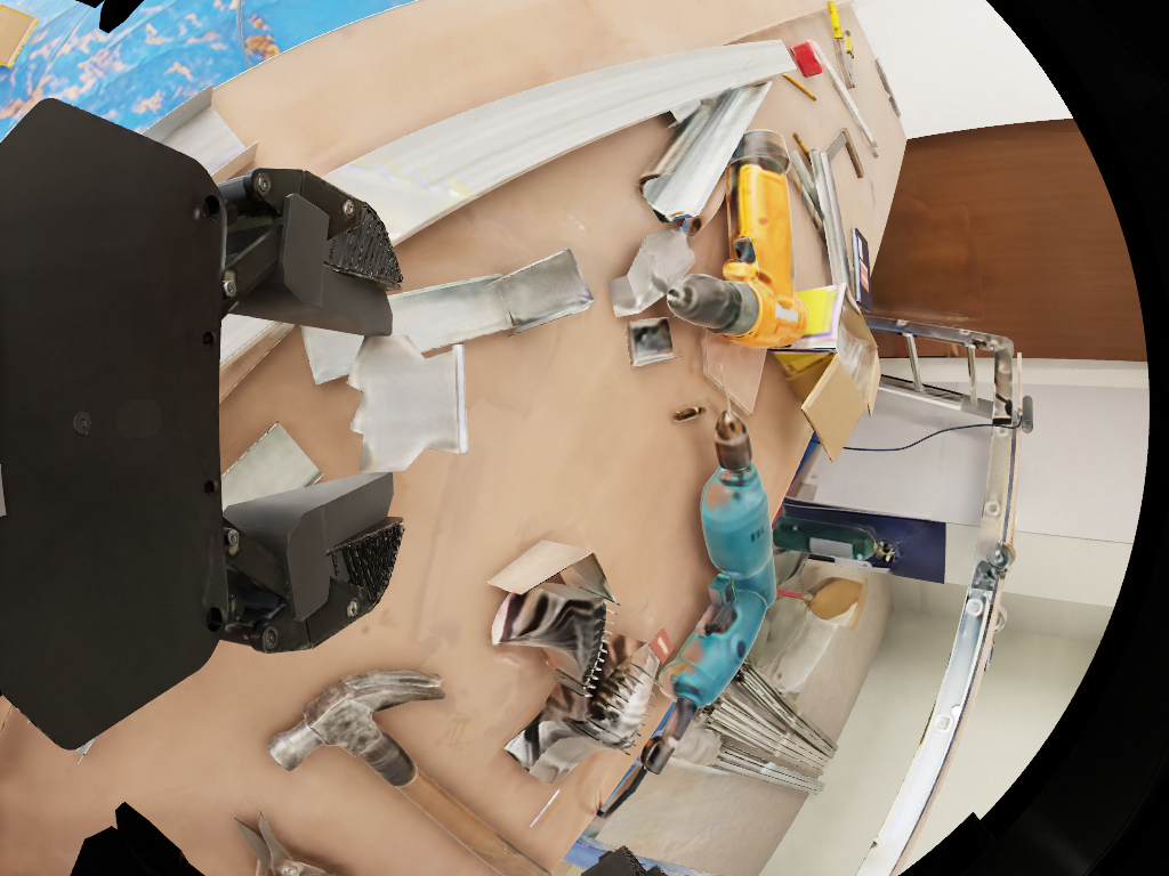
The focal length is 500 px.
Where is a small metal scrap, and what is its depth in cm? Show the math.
Position in the image: (404, 394)
Endpoints: (404, 335), (409, 466)
Size in pixels = sqrt((409 - 404)^2 + (466 - 335)^2) = 131 px
True size ≈ 5.1 cm
Depth = focal length * true size / size in pixels = 500 * 5.1 / 131 = 19.5 cm
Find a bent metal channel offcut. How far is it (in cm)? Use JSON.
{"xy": [534, 303], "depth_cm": 29.9}
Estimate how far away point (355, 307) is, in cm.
14.3
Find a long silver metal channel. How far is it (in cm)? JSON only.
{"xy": [426, 189], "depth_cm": 23.0}
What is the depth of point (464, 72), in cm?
25.4
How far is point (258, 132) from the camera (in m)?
0.183
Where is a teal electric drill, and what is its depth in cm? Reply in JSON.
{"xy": [750, 581], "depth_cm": 44.8}
